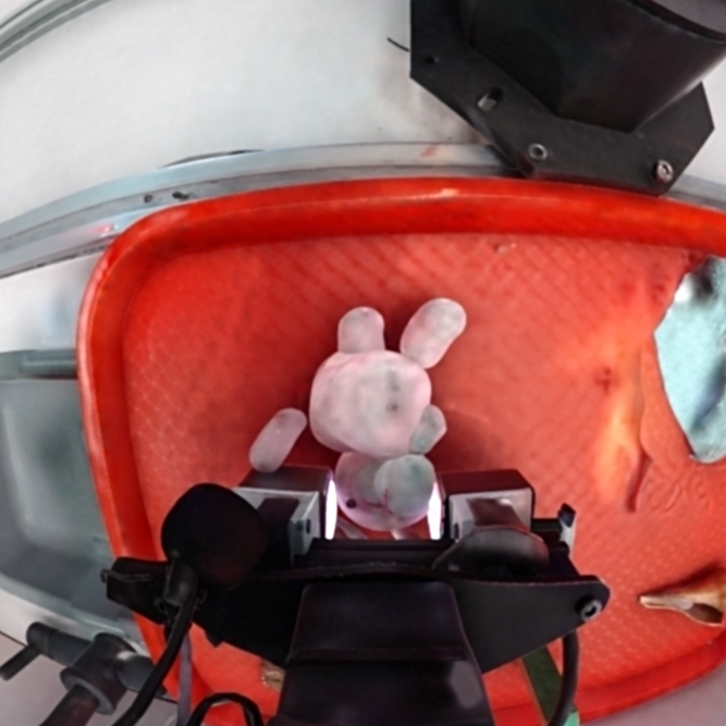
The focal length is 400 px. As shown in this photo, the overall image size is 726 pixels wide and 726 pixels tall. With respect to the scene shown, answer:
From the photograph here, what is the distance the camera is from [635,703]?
15.0 cm

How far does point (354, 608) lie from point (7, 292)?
0.837 ft

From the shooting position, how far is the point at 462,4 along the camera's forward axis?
0.118 m

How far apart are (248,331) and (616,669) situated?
0.949 feet

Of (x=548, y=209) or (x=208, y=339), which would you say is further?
(x=208, y=339)

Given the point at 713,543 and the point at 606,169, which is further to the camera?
the point at 713,543

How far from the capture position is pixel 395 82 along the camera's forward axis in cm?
17.1

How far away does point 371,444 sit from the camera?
0.377 feet

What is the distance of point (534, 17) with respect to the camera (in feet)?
0.291

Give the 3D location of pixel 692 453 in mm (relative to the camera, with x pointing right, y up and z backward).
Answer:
(167, -45, -151)

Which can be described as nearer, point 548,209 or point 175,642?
point 175,642

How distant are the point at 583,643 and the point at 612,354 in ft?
0.536

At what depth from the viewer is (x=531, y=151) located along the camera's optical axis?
12.4cm

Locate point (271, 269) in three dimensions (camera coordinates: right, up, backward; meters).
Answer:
(-0.037, 0.038, -0.156)

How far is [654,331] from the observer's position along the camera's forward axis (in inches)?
5.81

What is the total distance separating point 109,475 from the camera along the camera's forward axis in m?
0.154

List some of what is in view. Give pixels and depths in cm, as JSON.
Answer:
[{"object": "teal cloth", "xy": [700, 348], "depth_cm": 14.6}, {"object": "pink plush bunny", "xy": [355, 411], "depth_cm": 11.4}, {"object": "tap knob", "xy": [37, 637], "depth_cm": 16.8}]

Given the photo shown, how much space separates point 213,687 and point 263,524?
207mm
